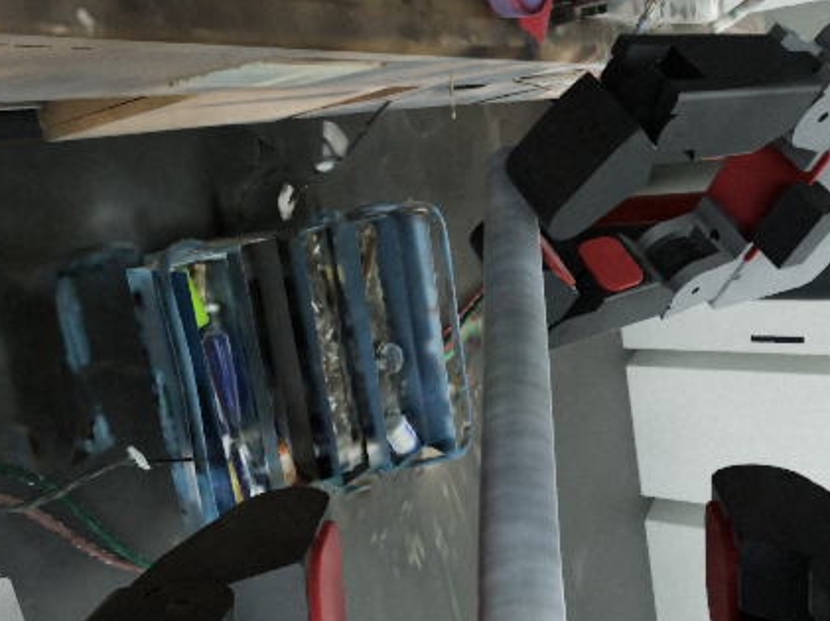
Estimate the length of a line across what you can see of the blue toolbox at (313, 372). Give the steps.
Real size ~ 41.3 cm
Opposite edges: (281, 230), (340, 486)
Apparent size = sqrt((340 - 281)**2 + (486 - 230)**2) = 263 px
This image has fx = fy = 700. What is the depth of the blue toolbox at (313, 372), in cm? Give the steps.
Distance from the camera = focal length * real size / apparent size = 700 * 41.3 / 263 = 109.9 cm
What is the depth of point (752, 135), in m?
0.305
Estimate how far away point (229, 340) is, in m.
0.891
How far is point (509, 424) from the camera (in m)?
0.219
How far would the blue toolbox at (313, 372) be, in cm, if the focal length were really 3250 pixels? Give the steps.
Distance from the camera = focal length * real size / apparent size = 3250 * 41.3 / 263 = 510.4 cm
